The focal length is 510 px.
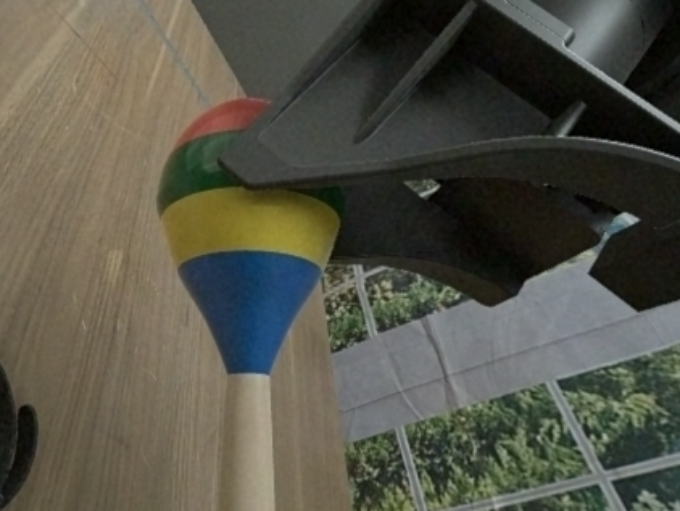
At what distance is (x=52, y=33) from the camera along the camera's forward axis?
0.369 metres

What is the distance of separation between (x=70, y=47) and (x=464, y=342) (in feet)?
2.041

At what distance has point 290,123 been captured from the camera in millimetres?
134

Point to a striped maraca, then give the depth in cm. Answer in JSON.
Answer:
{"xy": [242, 245], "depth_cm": 13.2}

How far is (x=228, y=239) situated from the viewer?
132 millimetres

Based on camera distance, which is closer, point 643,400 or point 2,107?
point 2,107

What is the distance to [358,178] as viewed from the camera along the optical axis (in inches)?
5.28

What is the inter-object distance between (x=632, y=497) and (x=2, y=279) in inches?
25.14

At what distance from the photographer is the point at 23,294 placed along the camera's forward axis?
10.38 inches

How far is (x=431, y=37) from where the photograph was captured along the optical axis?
0.504 ft

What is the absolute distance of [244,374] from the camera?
0.137 m

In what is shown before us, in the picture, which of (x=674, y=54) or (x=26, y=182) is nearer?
(x=674, y=54)

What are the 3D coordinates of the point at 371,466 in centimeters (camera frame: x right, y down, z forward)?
(3.2, 27.7, 72.1)

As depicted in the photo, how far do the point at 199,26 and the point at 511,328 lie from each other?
642mm

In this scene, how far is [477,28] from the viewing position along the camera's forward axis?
14.6 centimetres

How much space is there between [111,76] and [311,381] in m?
0.461

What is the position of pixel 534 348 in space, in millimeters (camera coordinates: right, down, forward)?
(241, 117, 735)

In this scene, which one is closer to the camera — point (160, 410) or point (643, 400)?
point (160, 410)
